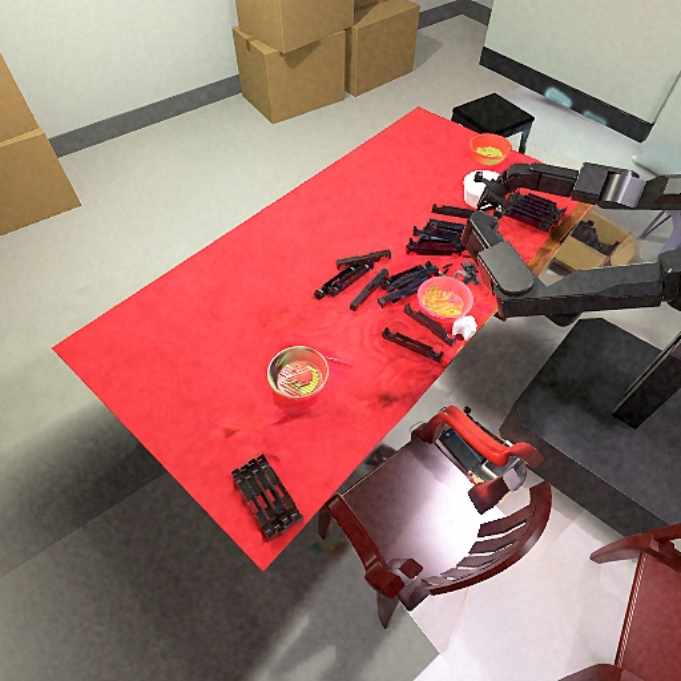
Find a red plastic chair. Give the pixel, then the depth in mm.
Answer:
(407, 534), 1350 mm

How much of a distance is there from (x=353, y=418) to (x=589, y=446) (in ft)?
2.614

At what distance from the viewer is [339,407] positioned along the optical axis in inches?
53.77

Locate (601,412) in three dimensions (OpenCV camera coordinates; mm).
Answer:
(865, 240, 1637)

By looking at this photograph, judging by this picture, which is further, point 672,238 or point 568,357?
point 672,238

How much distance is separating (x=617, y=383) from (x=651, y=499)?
1.318 ft

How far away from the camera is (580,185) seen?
154.1 centimetres

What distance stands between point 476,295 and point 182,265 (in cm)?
99.1

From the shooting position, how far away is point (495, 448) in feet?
4.273

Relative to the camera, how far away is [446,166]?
2.027 metres

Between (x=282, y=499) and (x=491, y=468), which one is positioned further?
(x=491, y=468)

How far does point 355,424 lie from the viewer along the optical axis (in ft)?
4.379

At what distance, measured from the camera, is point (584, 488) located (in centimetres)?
159.0

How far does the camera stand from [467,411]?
5.720 feet

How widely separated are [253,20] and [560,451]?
9.112 ft

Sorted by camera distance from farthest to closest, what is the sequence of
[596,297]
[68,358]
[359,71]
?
[359,71]
[68,358]
[596,297]

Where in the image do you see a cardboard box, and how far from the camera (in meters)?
(615,232), 2.320 meters

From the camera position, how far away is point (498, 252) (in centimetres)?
120.1

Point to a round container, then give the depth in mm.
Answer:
(314,362), 1445 mm

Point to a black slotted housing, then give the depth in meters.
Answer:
(270,475), 1.248 meters

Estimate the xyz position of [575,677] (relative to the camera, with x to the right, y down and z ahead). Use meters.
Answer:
(0.607, 0.872, 1.279)
